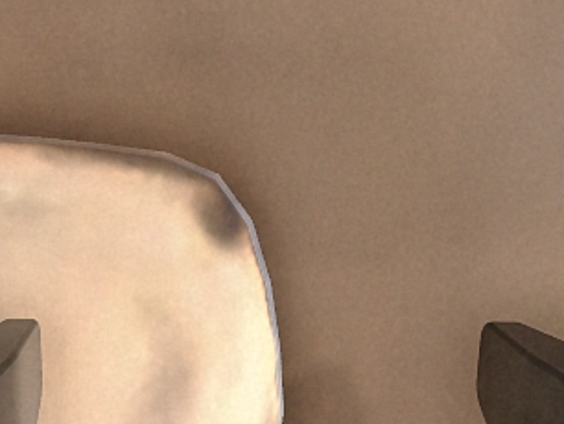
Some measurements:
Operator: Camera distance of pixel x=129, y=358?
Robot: 111 mm.
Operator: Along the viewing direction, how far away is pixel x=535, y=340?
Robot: 101 mm.
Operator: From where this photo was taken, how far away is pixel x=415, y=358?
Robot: 129 mm.
